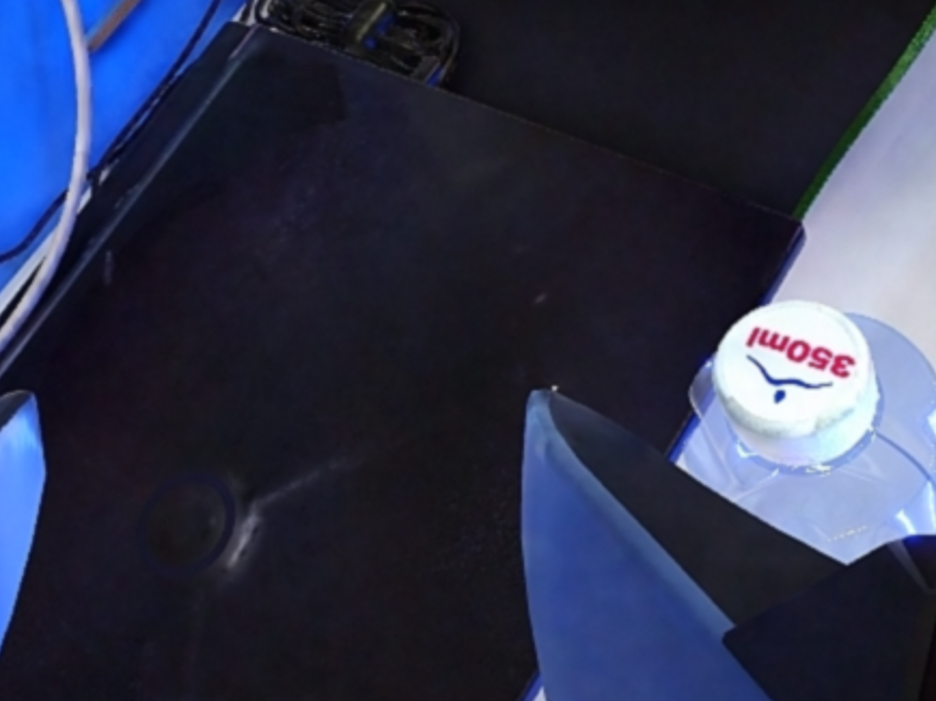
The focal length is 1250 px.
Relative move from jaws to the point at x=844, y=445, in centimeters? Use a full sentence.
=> To bring the fingertips to the point at x=844, y=445, the gripper must move 10.1 cm to the right, 6.5 cm down and 11.4 cm forward.
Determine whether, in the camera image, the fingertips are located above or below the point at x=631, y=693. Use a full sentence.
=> The fingertips appear above the point at x=631, y=693 in the camera image.
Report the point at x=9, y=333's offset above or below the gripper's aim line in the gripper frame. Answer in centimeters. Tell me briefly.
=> The gripper should go 12.8 cm down.
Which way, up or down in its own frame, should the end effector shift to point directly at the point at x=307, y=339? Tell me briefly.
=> Go down.
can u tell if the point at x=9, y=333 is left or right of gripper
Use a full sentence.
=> To grasp the point at x=9, y=333, the jaws have to slide left.
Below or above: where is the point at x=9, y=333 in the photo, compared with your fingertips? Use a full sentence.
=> The point at x=9, y=333 appears above the fingertips in the photo.
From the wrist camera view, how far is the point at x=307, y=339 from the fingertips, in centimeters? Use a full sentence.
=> Measured at the fingertips, my distance to the point at x=307, y=339 is 29.4 cm.
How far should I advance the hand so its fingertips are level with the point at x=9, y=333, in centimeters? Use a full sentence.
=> Along the gripper's pointing direction, the point at x=9, y=333 lies ahead of the fingertips by 31.6 cm.
